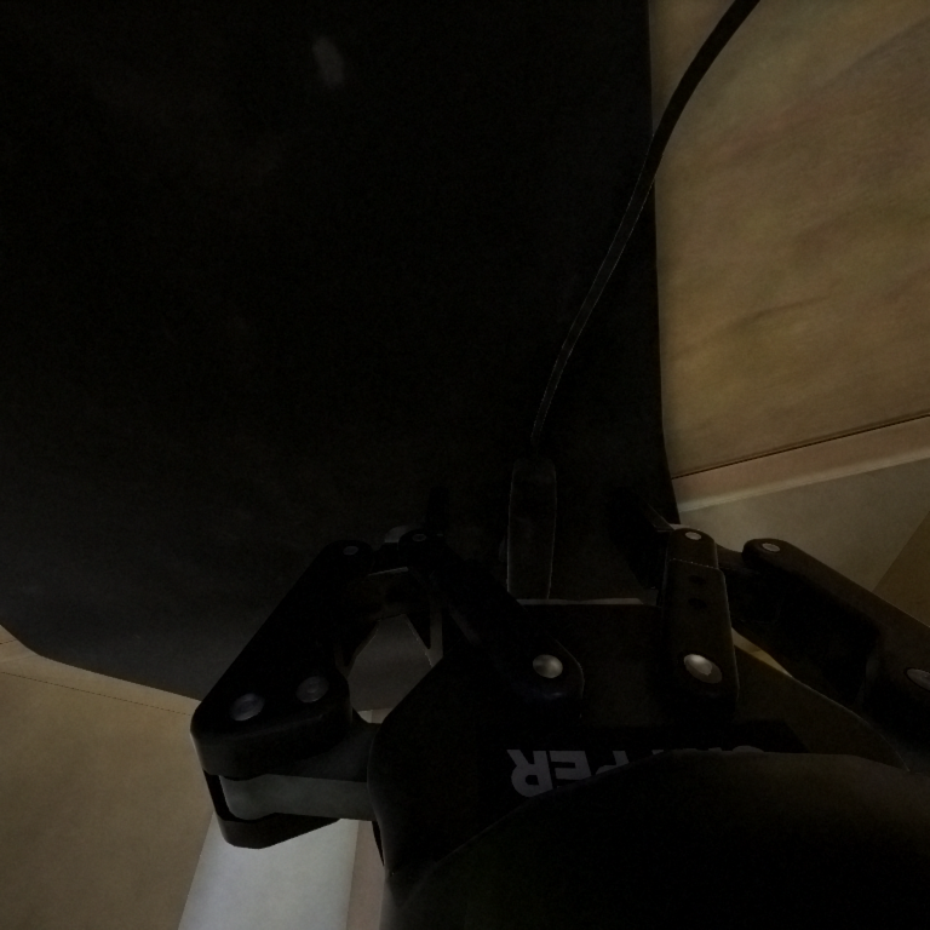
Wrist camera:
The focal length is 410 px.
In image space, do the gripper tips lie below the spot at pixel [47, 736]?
No.
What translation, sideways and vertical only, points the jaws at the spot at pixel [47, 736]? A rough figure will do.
Move 36 cm left and 24 cm down.
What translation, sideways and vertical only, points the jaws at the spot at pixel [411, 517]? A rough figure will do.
Move 5 cm left and 1 cm down.
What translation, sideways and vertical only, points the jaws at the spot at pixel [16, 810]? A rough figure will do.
Move 35 cm left and 27 cm down.
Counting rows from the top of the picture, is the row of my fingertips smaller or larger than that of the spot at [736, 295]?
The row number is larger for the fingertips.
